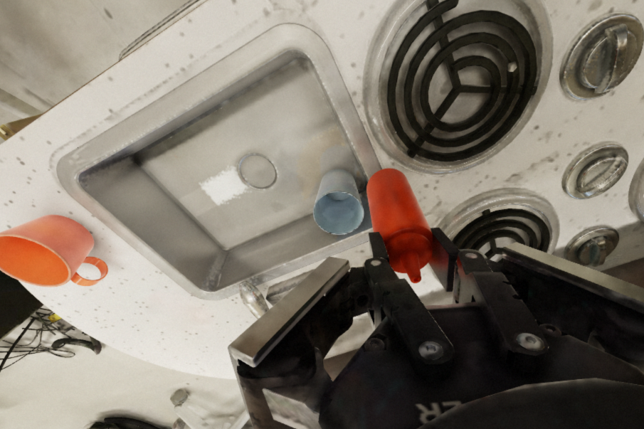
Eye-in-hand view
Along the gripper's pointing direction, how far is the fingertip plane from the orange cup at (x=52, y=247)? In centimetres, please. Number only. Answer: 6.5
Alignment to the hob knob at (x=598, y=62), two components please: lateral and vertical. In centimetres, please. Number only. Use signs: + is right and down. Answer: (+14.2, -10.2)
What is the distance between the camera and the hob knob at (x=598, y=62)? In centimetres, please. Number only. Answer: 19.7
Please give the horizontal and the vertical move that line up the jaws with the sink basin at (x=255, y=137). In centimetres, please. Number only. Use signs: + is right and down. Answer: (-12.4, -4.7)
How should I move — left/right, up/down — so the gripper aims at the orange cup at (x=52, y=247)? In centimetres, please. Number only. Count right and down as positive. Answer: (-27.2, +2.8)
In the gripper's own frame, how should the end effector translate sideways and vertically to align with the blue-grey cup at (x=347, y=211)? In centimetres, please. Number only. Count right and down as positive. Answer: (-3.2, +2.9)
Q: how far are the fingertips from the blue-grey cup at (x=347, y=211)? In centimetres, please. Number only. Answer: 15.0
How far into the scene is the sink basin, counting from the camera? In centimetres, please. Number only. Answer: 28.8
